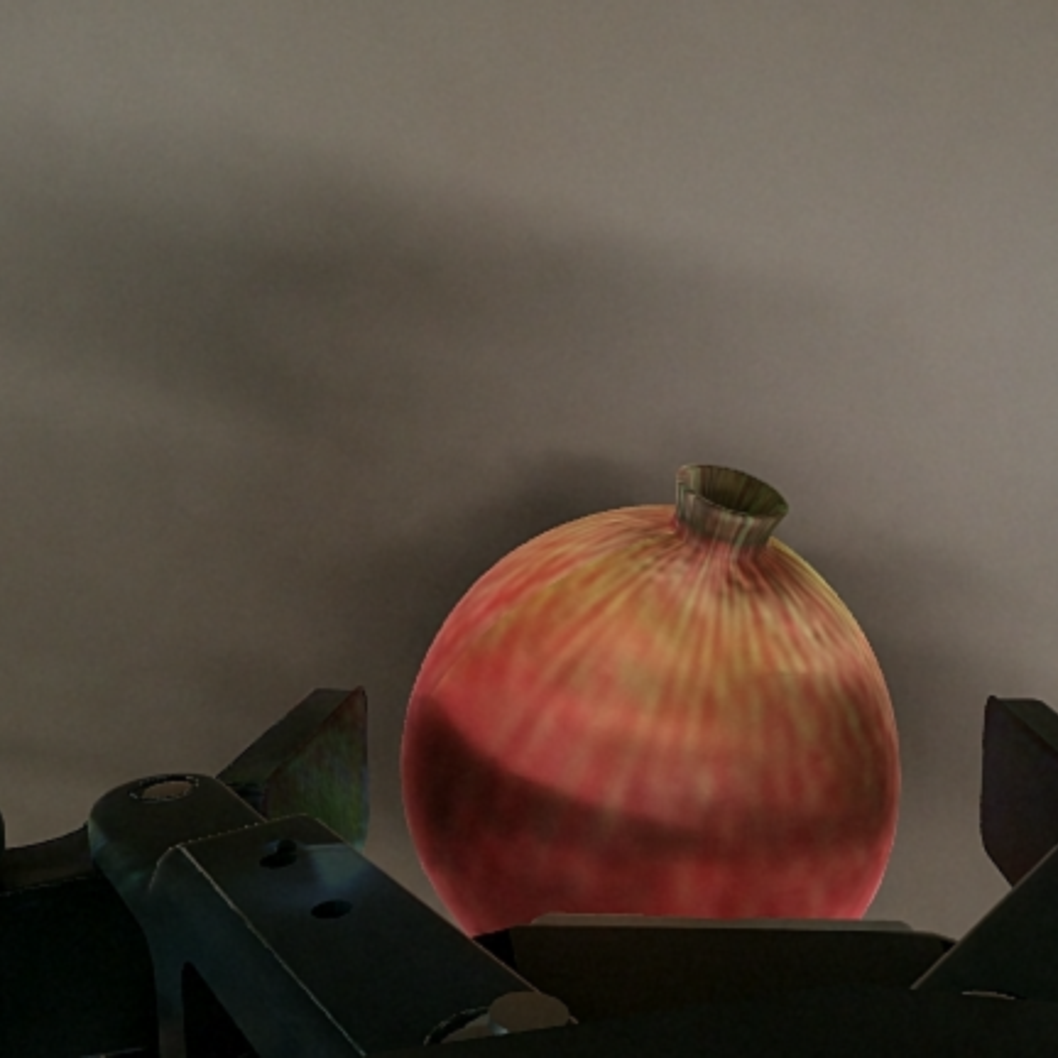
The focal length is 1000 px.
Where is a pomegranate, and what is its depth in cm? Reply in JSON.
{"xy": [755, 686], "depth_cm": 12.9}
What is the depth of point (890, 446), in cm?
19.0
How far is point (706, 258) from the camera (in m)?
0.19
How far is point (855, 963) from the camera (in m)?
0.07
